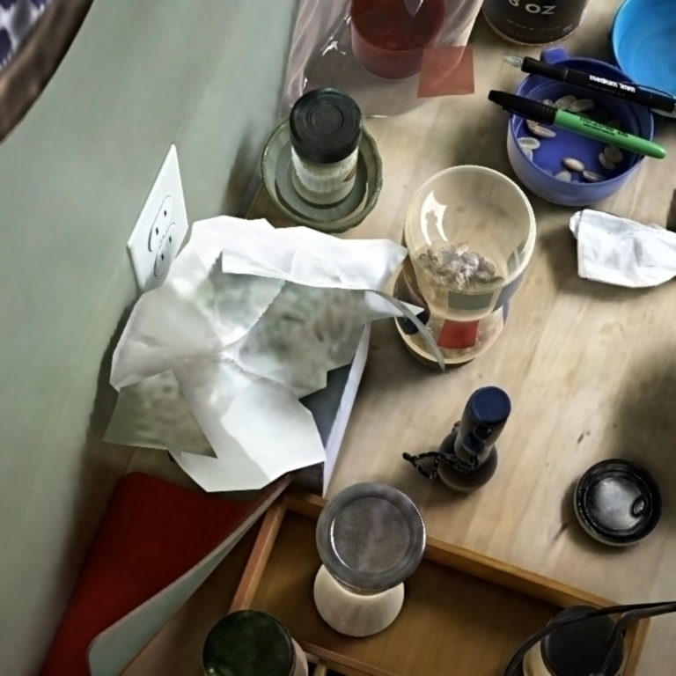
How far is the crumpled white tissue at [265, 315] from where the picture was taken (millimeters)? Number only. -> 895
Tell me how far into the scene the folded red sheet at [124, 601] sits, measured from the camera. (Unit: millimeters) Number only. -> 1022
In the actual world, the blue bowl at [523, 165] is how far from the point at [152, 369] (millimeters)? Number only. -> 365
